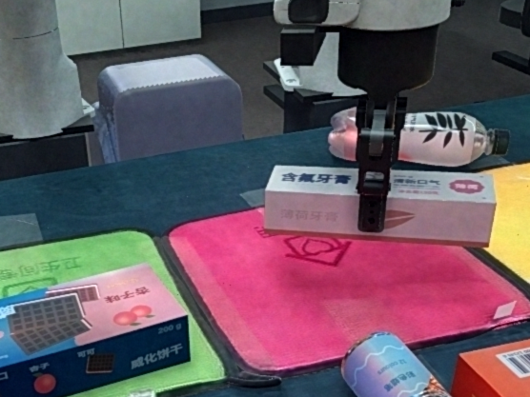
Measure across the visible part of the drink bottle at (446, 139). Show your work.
Real size: about 6.4 cm
Opposite edges: (446, 112), (446, 165)
Size in the image = 165 - 112 = 53 px
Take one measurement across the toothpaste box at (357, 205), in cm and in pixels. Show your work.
Real size: about 18.9 cm
Opposite edges: (265, 201), (495, 211)
Size in the image = sqrt((495 - 265)^2 + (211 - 201)^2) = 230 px
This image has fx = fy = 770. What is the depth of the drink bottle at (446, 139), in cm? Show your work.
Depth = focal length * real size / size in the image = 770 * 6.4 / 53 = 93.0 cm
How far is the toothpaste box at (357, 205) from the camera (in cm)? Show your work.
Depth = focal length * real size / size in the image = 770 * 18.9 / 230 = 63.3 cm
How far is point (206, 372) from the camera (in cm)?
65.2
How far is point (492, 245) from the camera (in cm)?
79.6
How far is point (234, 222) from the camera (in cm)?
87.3
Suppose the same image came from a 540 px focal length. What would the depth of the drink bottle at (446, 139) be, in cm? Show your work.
Depth = focal length * real size / size in the image = 540 * 6.4 / 53 = 65.2 cm
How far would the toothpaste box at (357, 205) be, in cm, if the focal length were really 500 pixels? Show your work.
Depth = focal length * real size / size in the image = 500 * 18.9 / 230 = 41.1 cm
